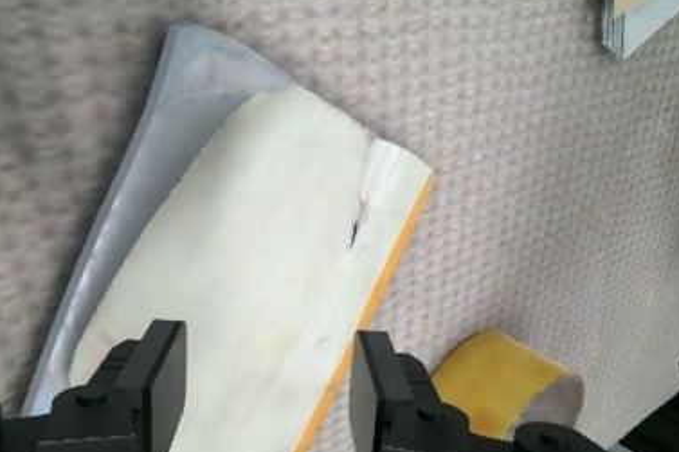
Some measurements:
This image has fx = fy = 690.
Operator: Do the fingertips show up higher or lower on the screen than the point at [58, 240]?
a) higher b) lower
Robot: b)
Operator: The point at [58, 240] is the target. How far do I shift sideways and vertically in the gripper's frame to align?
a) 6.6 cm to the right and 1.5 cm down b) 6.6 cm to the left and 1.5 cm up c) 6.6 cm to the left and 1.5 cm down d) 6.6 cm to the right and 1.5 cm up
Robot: b)
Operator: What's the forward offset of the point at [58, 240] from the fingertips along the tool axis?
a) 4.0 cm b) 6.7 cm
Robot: b)
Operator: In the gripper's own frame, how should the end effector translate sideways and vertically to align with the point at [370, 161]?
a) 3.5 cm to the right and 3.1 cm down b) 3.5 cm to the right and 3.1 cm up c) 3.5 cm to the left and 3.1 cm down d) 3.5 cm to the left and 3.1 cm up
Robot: b)
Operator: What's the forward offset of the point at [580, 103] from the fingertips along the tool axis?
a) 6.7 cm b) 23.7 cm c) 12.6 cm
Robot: b)
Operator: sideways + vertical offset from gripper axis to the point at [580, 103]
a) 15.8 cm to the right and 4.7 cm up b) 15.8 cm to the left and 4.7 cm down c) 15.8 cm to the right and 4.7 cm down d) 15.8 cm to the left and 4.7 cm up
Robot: a)
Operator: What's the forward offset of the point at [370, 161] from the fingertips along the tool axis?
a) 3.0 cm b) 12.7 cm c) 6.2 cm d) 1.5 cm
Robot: b)
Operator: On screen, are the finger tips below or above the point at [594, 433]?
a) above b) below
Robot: a)
